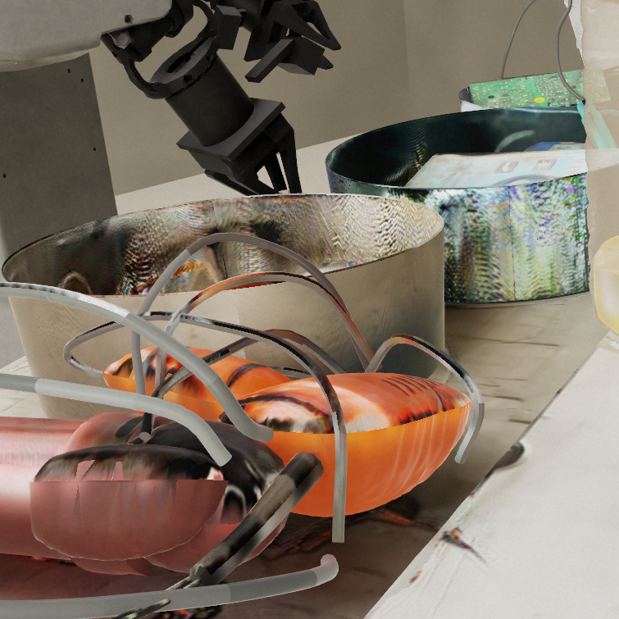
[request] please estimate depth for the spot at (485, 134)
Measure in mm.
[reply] 998 millimetres
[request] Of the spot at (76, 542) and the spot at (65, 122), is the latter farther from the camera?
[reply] Yep
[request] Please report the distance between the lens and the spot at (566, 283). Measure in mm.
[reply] 759 millimetres
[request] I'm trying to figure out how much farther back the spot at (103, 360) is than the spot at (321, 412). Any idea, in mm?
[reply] 171 millimetres
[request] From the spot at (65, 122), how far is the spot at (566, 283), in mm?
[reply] 618 millimetres
